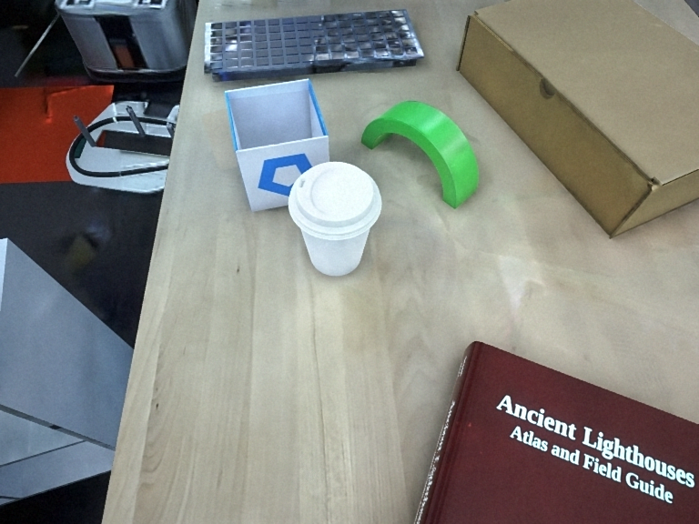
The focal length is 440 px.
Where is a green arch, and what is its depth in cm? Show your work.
Location: (458, 157)
Endpoints: (382, 113), (477, 181)
Apparent size = sqrt((477 - 382)**2 + (181 - 113)**2) = 117 px
Real size ~ 13.1 cm
Depth = focal length * real size / apparent size = 440 * 13.1 / 117 = 49.3 cm
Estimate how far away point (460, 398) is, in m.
0.356
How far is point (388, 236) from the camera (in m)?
0.484
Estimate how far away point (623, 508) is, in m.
0.318
